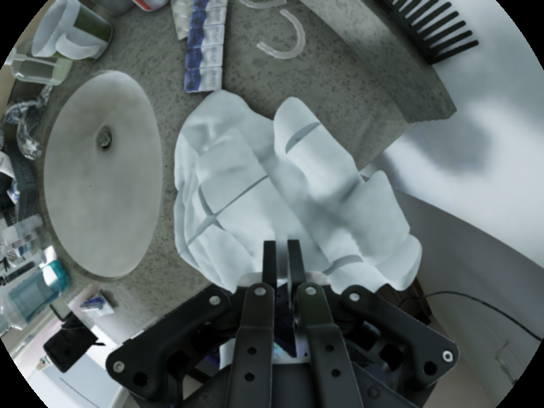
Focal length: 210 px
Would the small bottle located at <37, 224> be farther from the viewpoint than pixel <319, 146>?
Yes.

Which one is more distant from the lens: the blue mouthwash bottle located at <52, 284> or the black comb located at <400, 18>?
Looks like the blue mouthwash bottle.

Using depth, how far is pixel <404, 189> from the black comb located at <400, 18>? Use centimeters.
Approximately 37.6 centimeters.

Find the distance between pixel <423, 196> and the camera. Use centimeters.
Roughly 33.0 centimeters.

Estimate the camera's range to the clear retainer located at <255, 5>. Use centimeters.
I'd say 17.1 centimeters.

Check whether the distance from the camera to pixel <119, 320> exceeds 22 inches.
No.

